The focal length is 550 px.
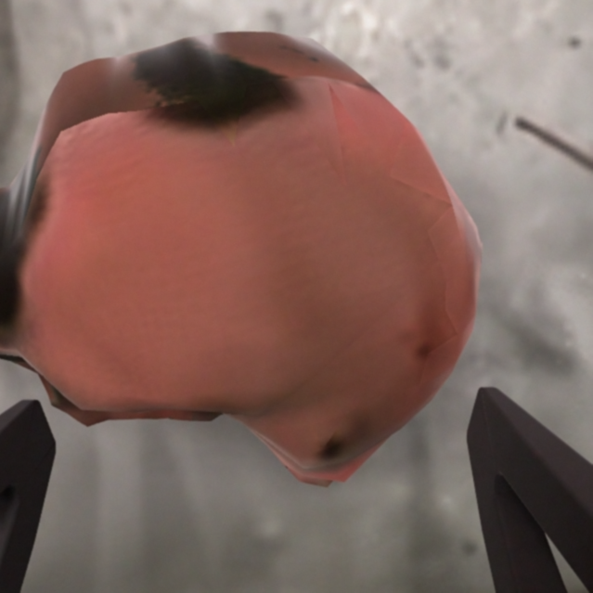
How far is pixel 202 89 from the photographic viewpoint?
0.311ft

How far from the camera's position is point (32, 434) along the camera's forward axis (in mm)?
99

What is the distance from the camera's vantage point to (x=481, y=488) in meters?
0.10

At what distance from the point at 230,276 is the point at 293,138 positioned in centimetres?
2.6

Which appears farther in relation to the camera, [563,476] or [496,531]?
[496,531]

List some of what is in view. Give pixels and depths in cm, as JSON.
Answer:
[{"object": "red rag", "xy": [244, 160], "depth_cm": 8.7}]

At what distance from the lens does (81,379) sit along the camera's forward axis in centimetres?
9.1

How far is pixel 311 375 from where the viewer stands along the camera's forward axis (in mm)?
83

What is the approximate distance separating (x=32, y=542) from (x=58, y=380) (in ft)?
0.10

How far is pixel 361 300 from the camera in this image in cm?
8.1

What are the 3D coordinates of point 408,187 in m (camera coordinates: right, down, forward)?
(0.018, -0.017, 0.087)

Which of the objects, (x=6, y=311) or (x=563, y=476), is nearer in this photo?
(x=563, y=476)

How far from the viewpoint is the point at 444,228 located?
8.7cm

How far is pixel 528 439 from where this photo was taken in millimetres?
80

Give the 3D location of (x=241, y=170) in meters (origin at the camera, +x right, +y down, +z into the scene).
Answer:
(-0.009, -0.020, 0.086)
